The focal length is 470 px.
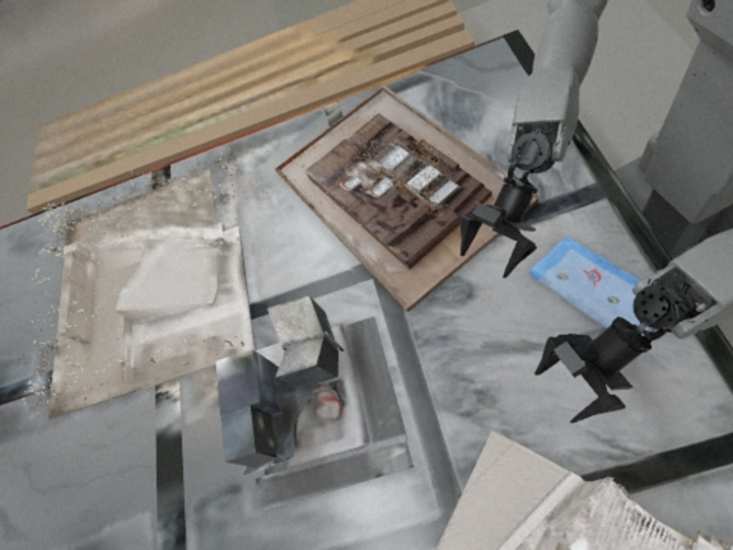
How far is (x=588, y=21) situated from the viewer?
0.865 metres

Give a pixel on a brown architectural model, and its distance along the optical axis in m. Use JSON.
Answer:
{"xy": [423, 228], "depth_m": 1.167}

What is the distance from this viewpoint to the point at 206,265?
4.252ft

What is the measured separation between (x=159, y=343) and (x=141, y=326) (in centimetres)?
8.5

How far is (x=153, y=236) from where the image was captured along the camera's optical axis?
1418 millimetres

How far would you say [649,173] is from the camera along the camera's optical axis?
44.10 inches

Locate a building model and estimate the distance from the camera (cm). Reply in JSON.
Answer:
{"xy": [325, 374], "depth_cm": 95.9}

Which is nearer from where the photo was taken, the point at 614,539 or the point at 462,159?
the point at 614,539

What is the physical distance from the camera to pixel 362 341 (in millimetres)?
1108

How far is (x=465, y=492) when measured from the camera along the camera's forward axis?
2.764 feet

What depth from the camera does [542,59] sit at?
2.830ft

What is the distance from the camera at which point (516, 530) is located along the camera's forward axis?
0.799m

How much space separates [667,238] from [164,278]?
52.27 inches

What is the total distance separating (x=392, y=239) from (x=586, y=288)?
1.488ft

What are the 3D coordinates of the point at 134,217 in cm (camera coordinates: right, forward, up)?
(-73.2, 147.4, 18.3)

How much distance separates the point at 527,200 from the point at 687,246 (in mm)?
743

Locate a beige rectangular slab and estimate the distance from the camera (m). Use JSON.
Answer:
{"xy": [139, 313], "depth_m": 1.229}

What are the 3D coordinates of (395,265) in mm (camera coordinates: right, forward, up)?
(70, 1172, 24)

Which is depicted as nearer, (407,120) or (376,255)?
(376,255)

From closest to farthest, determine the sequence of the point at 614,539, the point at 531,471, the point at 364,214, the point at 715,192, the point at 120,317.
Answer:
1. the point at 614,539
2. the point at 531,471
3. the point at 715,192
4. the point at 364,214
5. the point at 120,317
